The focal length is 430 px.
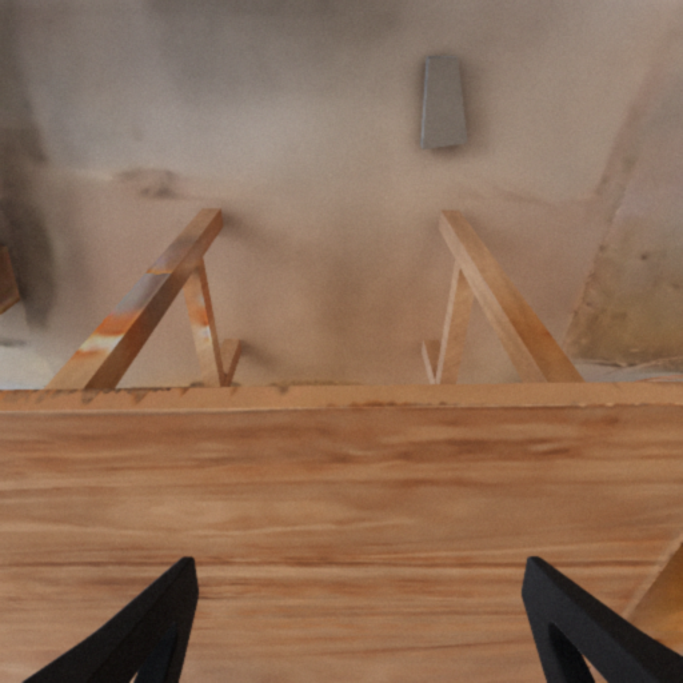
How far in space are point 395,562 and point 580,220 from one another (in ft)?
3.166

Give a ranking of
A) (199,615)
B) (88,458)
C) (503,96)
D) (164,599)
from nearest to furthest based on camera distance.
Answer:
(164,599)
(88,458)
(199,615)
(503,96)

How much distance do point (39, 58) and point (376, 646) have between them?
1051mm

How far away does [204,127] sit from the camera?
857 mm

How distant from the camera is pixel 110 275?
1.035m

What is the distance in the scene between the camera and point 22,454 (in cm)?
18.5

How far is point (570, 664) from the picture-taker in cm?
10.0

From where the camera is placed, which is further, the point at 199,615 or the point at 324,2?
the point at 324,2

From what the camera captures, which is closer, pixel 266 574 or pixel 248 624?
pixel 266 574

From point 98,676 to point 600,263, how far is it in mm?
1171

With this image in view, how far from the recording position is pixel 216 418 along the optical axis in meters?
0.173

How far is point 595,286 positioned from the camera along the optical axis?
1.050 m

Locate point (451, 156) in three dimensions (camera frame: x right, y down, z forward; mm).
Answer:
(225, -378, 887)

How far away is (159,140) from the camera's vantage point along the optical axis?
0.870 meters

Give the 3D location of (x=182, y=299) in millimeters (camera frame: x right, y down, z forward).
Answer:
(-393, -104, 1071)

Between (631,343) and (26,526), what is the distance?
51.63 inches

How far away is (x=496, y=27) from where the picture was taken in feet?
2.518
